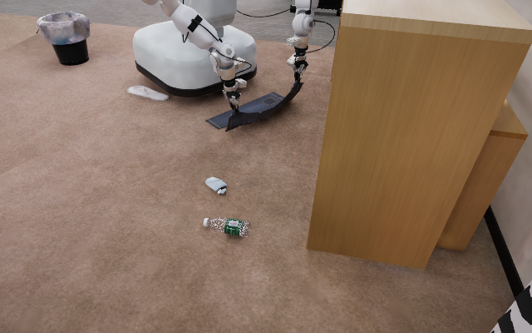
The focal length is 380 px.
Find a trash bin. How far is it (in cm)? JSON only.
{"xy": [61, 25], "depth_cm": 219.1}
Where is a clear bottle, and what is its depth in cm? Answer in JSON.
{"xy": [230, 228], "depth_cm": 129.5}
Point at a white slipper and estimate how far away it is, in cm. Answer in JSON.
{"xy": [139, 91], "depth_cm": 212.0}
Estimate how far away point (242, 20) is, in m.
3.222
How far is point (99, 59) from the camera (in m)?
2.476
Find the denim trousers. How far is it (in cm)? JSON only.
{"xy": [253, 107], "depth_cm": 203.3}
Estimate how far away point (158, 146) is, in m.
1.733
